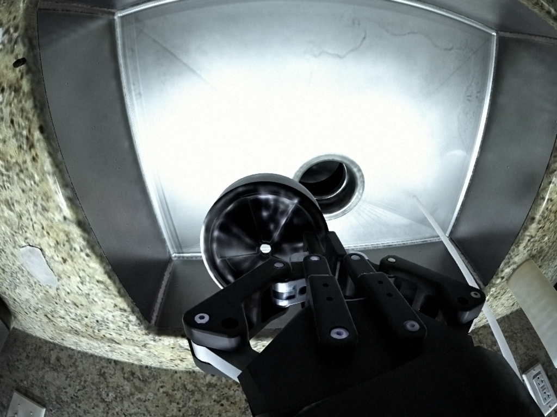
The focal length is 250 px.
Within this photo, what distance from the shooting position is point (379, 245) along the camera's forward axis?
1.362 ft

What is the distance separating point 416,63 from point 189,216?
0.386 metres

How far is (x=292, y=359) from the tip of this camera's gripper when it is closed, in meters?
0.108

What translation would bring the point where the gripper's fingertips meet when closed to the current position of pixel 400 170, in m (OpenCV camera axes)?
(0.154, -0.081, 0.175)

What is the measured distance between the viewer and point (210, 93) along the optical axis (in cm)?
27.1

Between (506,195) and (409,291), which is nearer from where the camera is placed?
(409,291)

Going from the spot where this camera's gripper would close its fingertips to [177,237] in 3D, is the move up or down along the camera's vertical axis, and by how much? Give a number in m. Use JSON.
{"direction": "down", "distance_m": 0.023}

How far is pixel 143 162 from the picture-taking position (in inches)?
12.13

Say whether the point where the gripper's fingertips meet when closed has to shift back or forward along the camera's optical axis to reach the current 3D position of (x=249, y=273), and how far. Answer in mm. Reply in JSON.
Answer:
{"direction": "back", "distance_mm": 61}

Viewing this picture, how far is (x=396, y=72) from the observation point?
263 mm

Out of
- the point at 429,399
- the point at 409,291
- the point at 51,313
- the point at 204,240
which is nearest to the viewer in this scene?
the point at 429,399

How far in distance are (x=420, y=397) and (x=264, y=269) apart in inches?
3.50

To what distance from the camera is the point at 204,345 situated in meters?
0.075

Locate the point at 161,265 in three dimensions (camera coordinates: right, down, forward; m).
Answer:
(-0.183, 0.089, 0.360)

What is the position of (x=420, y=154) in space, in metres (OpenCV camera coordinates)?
(0.210, -0.080, 0.329)

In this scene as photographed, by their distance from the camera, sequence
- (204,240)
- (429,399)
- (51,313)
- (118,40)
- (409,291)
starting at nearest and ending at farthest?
(429,399) → (409,291) → (204,240) → (118,40) → (51,313)

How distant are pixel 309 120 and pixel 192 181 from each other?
17.6cm

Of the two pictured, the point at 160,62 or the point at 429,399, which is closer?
the point at 429,399

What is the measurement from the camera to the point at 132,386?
0.304 meters

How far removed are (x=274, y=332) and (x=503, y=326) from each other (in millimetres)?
501

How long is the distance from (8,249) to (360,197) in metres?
0.510

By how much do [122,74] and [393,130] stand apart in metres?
0.359

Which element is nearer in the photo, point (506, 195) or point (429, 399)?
point (429, 399)

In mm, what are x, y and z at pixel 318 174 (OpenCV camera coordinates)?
(78, -66, 485)

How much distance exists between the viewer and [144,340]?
28.7 cm

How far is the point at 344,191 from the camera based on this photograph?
15.54 inches

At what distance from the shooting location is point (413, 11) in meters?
0.213
